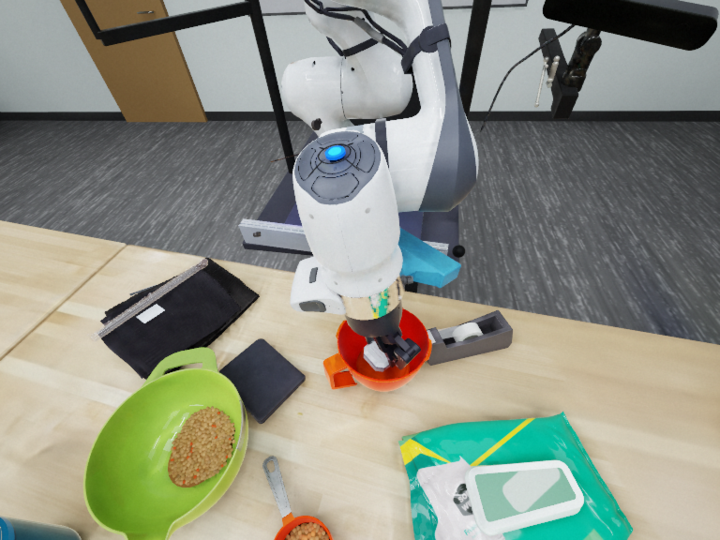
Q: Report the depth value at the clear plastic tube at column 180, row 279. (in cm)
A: 65.3 cm.
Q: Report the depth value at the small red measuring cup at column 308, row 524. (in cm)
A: 40.6 cm.
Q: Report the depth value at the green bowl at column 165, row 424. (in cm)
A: 48.7 cm.
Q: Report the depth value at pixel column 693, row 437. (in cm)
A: 45.5 cm.
